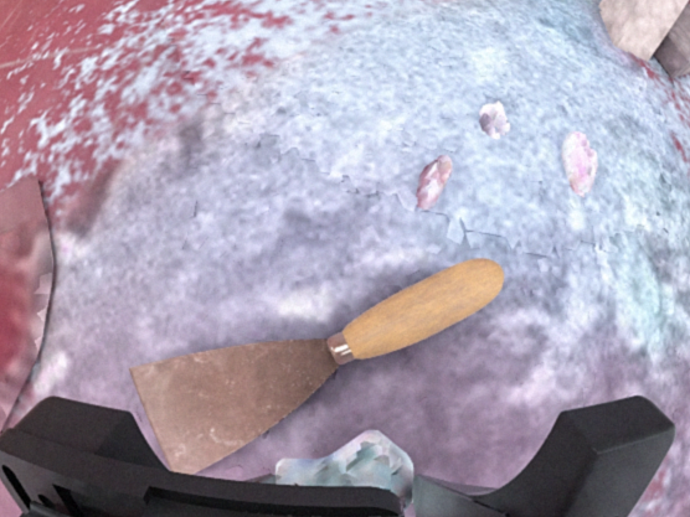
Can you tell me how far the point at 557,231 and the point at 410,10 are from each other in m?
0.212

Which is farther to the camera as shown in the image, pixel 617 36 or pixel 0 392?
pixel 617 36

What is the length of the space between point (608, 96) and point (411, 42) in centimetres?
18.0

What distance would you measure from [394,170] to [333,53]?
10.5 centimetres

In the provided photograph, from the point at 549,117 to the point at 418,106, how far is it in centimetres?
10.2

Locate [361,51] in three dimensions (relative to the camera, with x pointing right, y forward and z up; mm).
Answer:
(13, 253, 154)

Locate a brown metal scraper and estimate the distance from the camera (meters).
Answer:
[233, 410], 0.191 meters

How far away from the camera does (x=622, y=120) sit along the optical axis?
0.247 metres

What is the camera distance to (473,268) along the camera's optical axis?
19.5 cm

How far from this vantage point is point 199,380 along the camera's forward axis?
196mm

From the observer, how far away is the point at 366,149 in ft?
0.762

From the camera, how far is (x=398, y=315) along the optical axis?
189 millimetres

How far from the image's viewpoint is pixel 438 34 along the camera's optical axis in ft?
0.852

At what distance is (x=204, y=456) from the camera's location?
0.186 metres

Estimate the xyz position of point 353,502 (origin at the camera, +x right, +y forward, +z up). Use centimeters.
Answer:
(0.1, 3.5, -2.6)

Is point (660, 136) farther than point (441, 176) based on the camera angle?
Yes

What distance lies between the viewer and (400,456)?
14.1 cm

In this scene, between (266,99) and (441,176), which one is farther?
(266,99)
